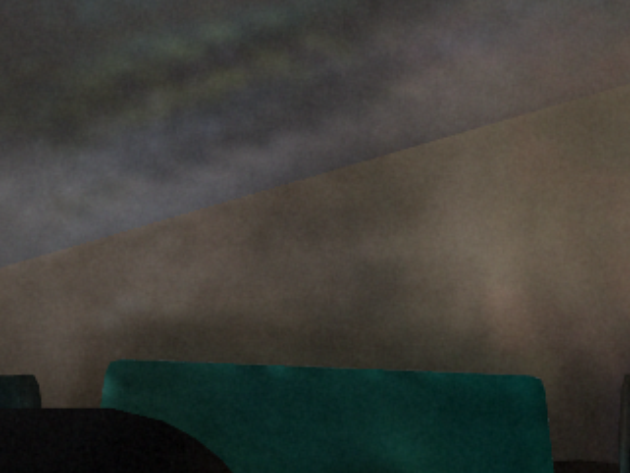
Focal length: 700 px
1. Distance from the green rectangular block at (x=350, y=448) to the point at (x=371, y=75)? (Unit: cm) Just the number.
6.3
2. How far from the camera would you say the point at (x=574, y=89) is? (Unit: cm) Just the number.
12.2
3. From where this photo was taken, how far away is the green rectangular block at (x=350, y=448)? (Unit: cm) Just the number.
10.3
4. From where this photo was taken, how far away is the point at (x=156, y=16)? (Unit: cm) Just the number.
11.3
